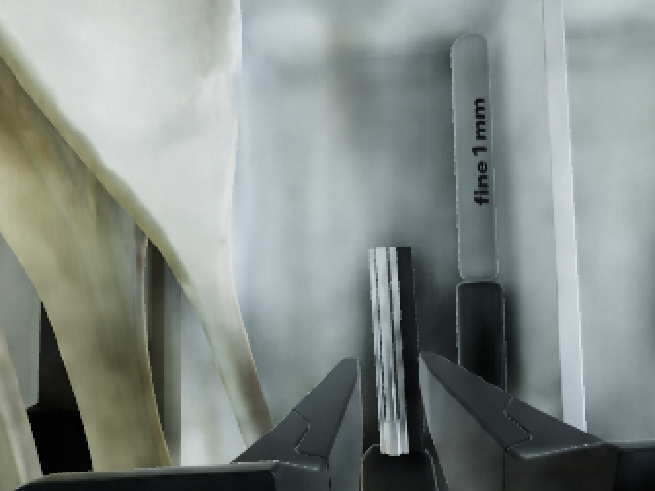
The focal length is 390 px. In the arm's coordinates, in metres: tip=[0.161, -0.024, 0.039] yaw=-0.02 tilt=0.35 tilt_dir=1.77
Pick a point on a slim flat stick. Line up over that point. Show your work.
Slim flat stick: pixel (480, 291)
Where the gripper would land: (389, 366)
Gap right in the picture ≈ 0.028 m
Gap up in the picture ≈ 0.022 m
Picture right, in the arm's axes = (cos(yaw), sin(yaw)) = (cos(-0.02), sin(-0.02)) = (1.000, -0.020)
Picture up, in the arm's axes = (-sin(yaw), cos(yaw)) = (0.020, 1.000)
Move = gap right × picture right + gap up × picture up = 0.028 × (1.000, -0.020) + 0.022 × (0.020, 1.000) = (0.028, 0.021) m
Goal = tip + move = (0.161, -0.024) + (0.028, 0.021) = (0.189, -0.003) m
Length of the move = √(0.028² + 0.021²) = 0.035 m
Lined up before the move (within 0.02 m)? 0.035 ≥ 0.02, so no
